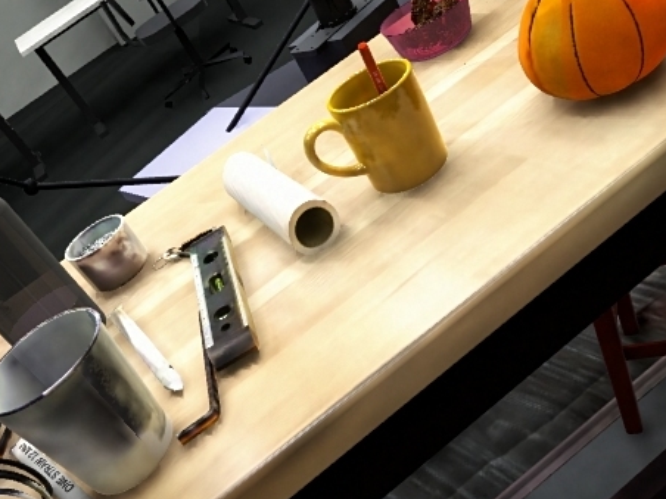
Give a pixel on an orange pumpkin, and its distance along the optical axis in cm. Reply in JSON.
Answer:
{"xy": [572, 36], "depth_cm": 62.9}

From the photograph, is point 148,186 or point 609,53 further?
point 148,186

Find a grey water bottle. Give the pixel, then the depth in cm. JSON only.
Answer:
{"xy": [2, 273], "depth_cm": 71.0}

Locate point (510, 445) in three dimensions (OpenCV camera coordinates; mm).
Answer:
(388, 429, 1639)

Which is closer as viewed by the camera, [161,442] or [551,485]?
[161,442]

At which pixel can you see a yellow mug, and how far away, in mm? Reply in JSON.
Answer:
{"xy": [380, 130], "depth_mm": 678}

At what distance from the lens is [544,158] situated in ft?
2.142

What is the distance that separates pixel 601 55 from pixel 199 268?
42.1 cm

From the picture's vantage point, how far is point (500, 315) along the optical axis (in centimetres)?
57.1

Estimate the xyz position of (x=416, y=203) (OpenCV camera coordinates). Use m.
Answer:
(0.077, -0.042, 0.695)

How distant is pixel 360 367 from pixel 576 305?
199mm

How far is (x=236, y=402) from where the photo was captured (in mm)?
594

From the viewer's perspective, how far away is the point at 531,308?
60.3 cm

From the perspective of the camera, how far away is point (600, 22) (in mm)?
618

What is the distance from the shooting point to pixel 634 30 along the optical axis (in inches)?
24.32

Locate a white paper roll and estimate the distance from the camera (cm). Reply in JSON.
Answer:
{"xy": [279, 212], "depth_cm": 70.6}

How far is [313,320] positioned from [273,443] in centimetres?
12.6

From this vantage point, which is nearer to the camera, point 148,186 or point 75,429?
point 75,429

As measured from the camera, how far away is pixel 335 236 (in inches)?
27.93

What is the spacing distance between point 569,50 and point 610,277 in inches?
7.64

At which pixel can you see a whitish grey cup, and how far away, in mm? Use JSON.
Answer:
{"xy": [92, 381], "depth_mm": 524}

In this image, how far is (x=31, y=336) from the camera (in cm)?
58.8
